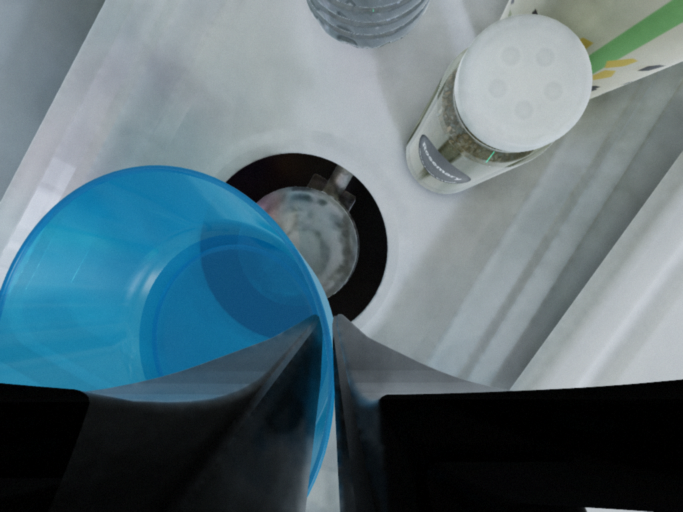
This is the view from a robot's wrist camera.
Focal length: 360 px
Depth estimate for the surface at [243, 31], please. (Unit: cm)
19.3 cm
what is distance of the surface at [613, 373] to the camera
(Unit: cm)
13.2 cm
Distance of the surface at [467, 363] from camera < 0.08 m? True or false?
false
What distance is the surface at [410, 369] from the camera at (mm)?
45 mm
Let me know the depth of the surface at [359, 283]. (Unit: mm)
253 mm
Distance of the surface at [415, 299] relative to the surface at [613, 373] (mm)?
90 mm
